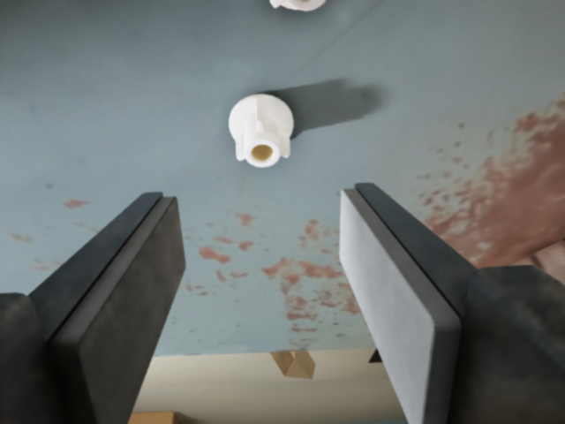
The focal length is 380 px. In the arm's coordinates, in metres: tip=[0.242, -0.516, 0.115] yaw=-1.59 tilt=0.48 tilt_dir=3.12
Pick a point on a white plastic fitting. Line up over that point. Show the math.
White plastic fitting: at (258, 139)
Spot straight below the gripper: (256, 79)
Offset right in the picture ~ -0.001 m
Offset up in the picture ~ -0.011 m
Picture right, in the arm's axes = (cos(yaw), sin(yaw)) = (cos(-1.59), sin(-1.59)) = (-0.019, -1.000)
Picture up, in the arm's axes = (-sin(yaw), cos(yaw)) = (1.000, -0.019)
Move = offset right * picture right + offset up * picture up = -0.001 * (-0.019, -1.000) + (-0.011) * (1.000, -0.019) = (-0.011, 0.001) m
Target = tip + move = (0.242, -0.516) + (-0.011, 0.001) = (0.231, -0.515) m
Length of the move = sqrt((-0.011)**2 + 0.001**2) = 0.011 m
Lined up before the move (within 0.02 m)? 0.011 < 0.02, so yes
